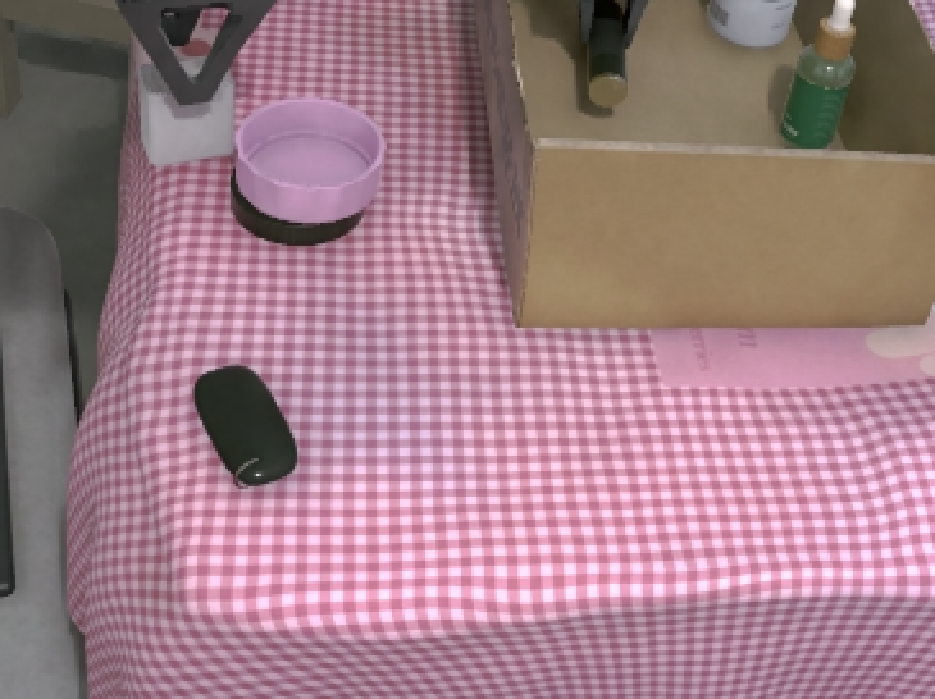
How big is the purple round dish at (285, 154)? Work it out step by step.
Physical span ≈ 6.6 cm
Opposite edges: (235, 160), (383, 160)
Span in the image = 383 - 235 = 148 px
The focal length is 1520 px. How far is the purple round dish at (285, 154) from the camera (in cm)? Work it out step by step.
Distance = focal length · physical span / span in the image = 1520 · 6.6 / 148 = 67.8 cm
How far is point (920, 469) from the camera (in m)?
0.655
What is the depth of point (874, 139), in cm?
80.3
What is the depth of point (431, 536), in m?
0.595
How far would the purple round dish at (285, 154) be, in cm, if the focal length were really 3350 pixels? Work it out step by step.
Distance = focal length · physical span / span in the image = 3350 · 6.6 / 148 = 149.4 cm
